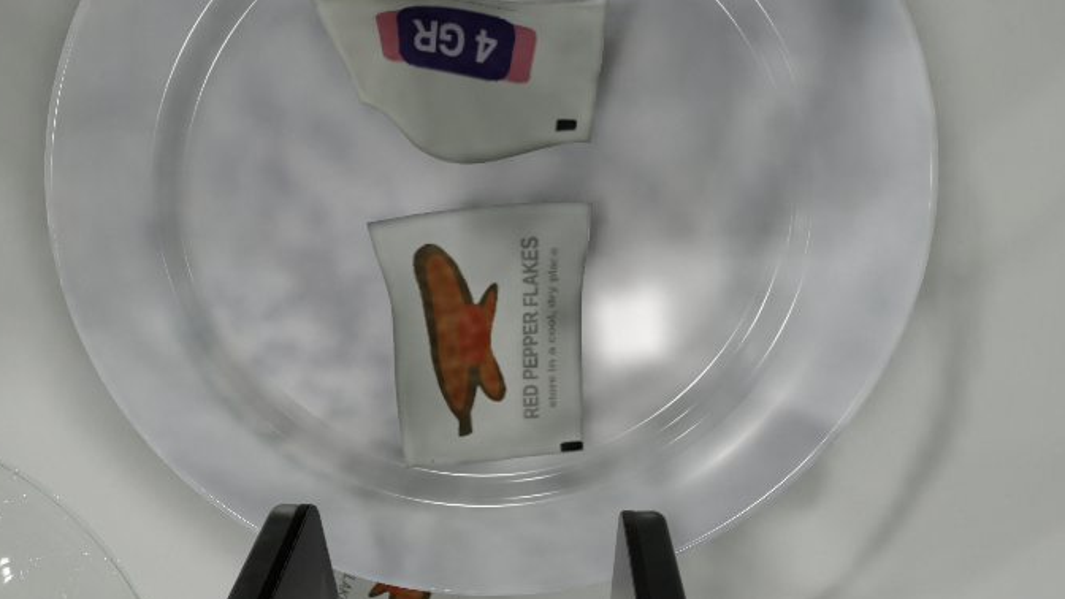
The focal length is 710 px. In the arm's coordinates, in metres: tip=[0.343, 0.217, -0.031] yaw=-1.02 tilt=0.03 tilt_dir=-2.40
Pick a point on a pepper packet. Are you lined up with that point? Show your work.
Pepper packet: at (479, 392)
Spot straight below the gripper: (487, 386)
Error right in the image ≈ -0.002 m
Error up in the image ≈ -0.001 m
Image right, in the arm's axes = (cos(yaw), sin(yaw)) = (cos(-1.02), sin(-1.02)) = (0.523, -0.852)
Image up, in the arm's axes = (-sin(yaw), cos(yaw)) = (0.852, 0.523)
Move = error right × image right + error up × image up = -0.002 × (0.523, -0.852) + (-0.001) × (0.852, 0.523) = (-0.002, 0.001) m
Target = tip + move = (0.343, 0.217) + (-0.002, 0.001) = (0.341, 0.218) m
Length of the move = √((-0.002)² + 0.001²) = 0.002 m
Lined up (within 0.02 m)? 0.002 < 0.02, so yes
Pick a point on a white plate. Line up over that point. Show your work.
White plate: at (786, 84)
Spot straight below the gripper: (487, 386)
Error right in the image ≈ 0.059 m
Error up in the image ≈ 0.065 m
Image right, in the arm's axes = (cos(yaw), sin(yaw)) = (cos(-1.02), sin(-1.02)) = (0.523, -0.852)
Image up, in the arm's axes = (-sin(yaw), cos(yaw)) = (0.852, 0.523)
Move = error right × image right + error up × image up = 0.059 × (0.523, -0.852) + 0.065 × (0.852, 0.523) = (0.086, -0.016) m
Target = tip + move = (0.343, 0.217) + (0.086, -0.016) = (0.429, 0.201) m
Length of the move = √(0.086² + (-0.016)²) = 0.087 m
Lined up before the move (within 0.02 m)? 0.087 ≥ 0.02, so no
